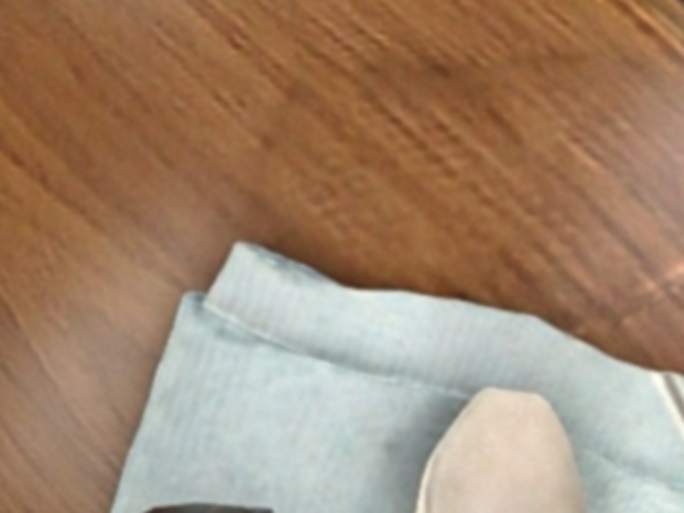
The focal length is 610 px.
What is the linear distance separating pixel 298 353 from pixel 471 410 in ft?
0.095

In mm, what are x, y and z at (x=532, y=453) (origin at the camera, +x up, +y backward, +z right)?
(-26, -74, 25)

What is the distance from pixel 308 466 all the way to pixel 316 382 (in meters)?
0.015

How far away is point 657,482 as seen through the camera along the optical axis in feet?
0.295

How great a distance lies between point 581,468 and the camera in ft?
0.301

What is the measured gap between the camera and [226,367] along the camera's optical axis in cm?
9.6

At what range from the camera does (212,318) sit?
96mm

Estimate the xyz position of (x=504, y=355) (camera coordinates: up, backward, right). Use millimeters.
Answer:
(-16, -96, 26)

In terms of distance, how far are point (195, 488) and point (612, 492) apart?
72 millimetres

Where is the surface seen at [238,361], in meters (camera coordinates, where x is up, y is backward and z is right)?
(-0.017, -0.096, -0.017)

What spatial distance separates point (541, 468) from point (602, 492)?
0.093 ft

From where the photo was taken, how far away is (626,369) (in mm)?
93

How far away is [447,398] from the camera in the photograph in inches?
3.69

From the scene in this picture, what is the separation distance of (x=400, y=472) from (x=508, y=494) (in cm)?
2.6

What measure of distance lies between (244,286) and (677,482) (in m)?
0.083

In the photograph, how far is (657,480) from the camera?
92 mm

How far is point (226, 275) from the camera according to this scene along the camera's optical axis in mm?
97

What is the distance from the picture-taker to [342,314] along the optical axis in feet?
0.318
